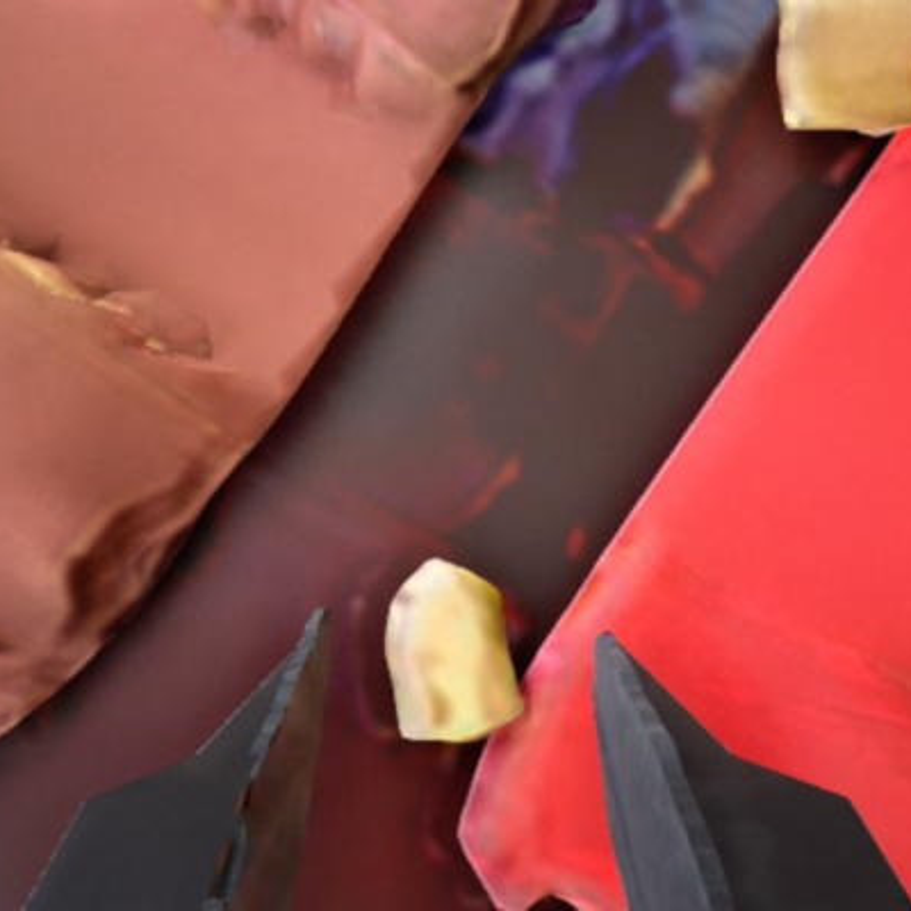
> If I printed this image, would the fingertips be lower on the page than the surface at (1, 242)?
yes
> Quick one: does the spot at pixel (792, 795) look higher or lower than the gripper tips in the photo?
lower
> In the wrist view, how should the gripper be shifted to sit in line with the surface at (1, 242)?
5.5 centimetres to the left; 4.3 centimetres up
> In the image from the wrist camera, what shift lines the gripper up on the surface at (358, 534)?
1.2 centimetres to the left; 0.7 centimetres up
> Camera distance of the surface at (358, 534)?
10.4 centimetres
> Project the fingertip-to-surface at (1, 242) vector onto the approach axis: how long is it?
1.9 centimetres
